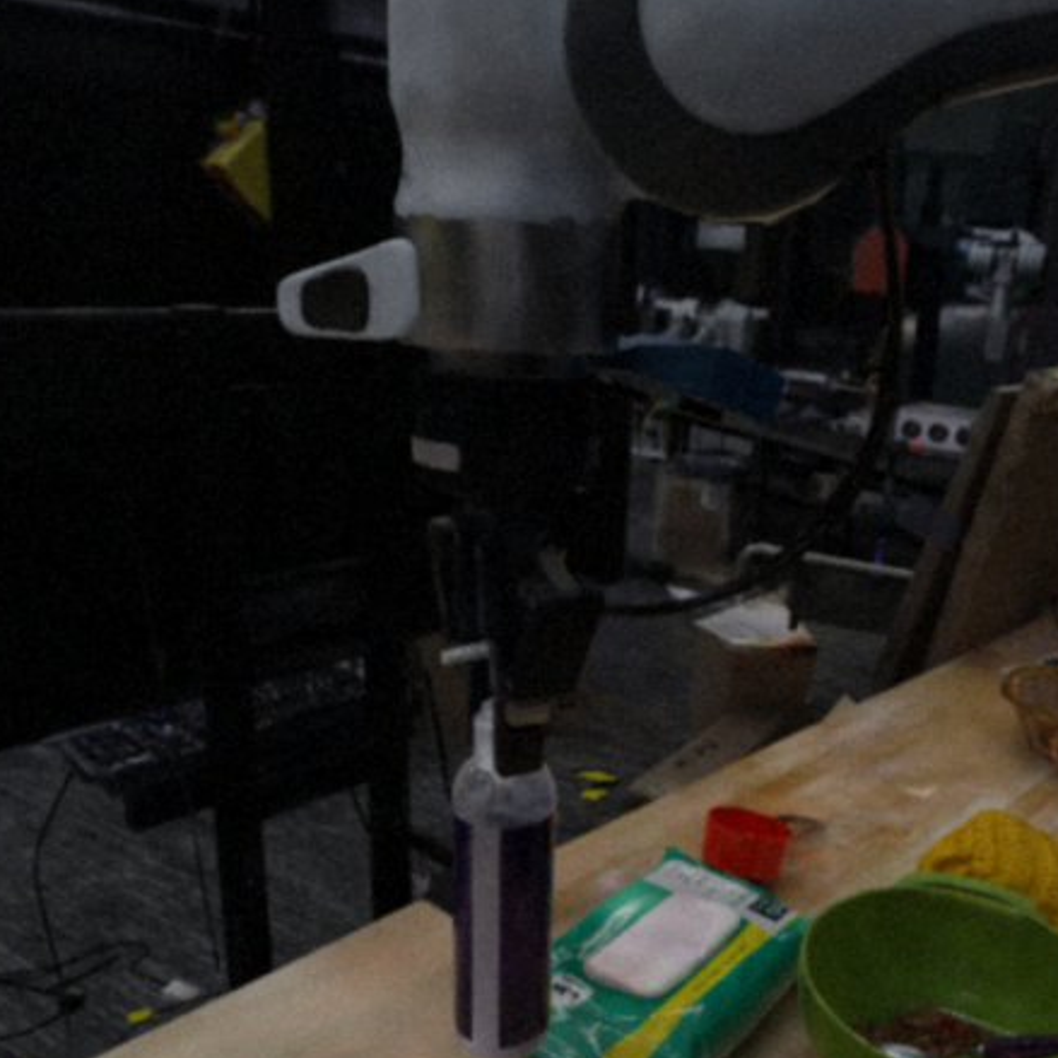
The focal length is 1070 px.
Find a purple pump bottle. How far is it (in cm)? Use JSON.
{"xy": [519, 996], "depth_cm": 51.1}
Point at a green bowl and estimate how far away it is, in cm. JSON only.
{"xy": [876, 977], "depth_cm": 72.4}
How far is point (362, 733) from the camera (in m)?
1.800
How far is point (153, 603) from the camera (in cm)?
138.9
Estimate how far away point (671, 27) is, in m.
0.276
